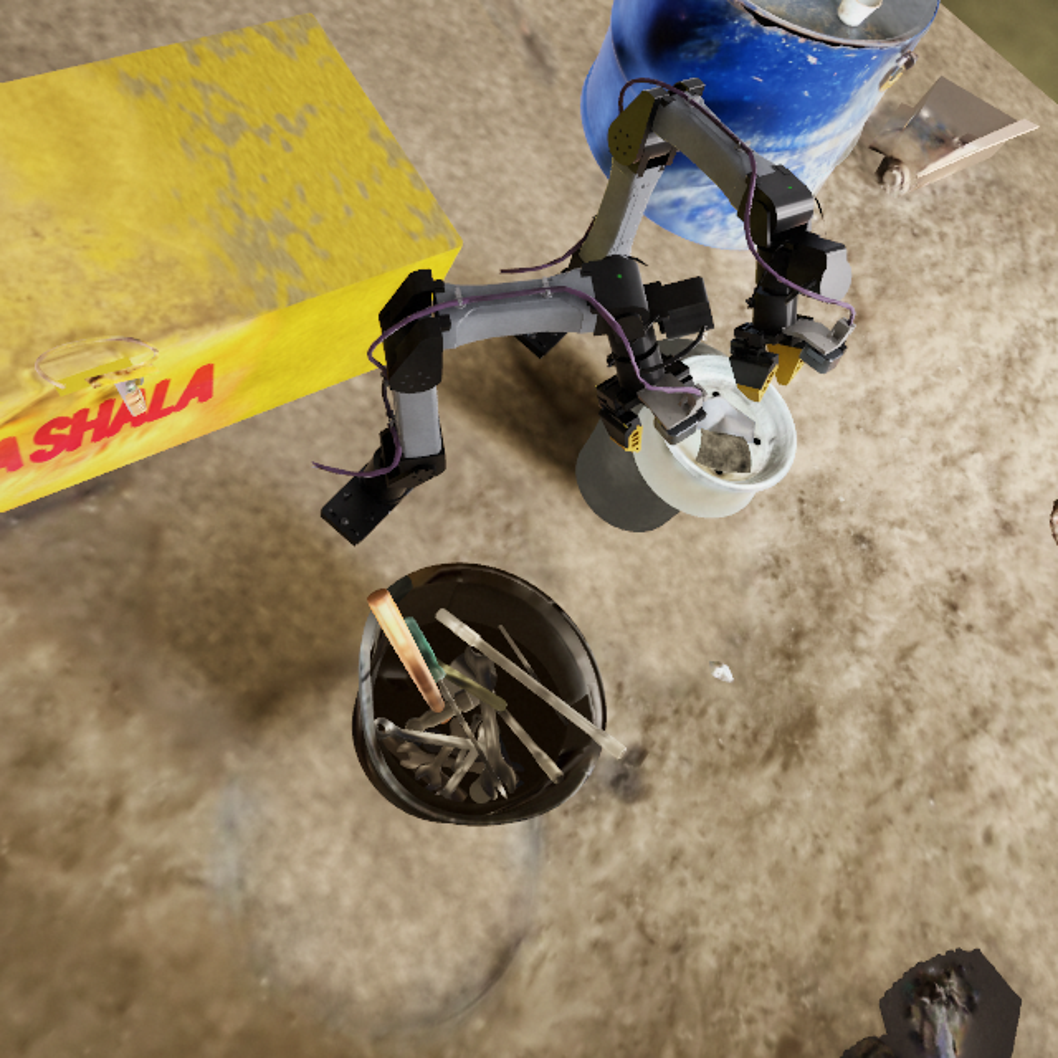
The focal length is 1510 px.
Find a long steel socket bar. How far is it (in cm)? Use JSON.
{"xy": [443, 615], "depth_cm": 195.3}
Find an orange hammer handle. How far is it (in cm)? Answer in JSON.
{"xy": [417, 663], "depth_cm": 187.2}
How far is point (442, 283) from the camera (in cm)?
170.7
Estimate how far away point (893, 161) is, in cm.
270.9
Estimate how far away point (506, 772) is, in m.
1.91
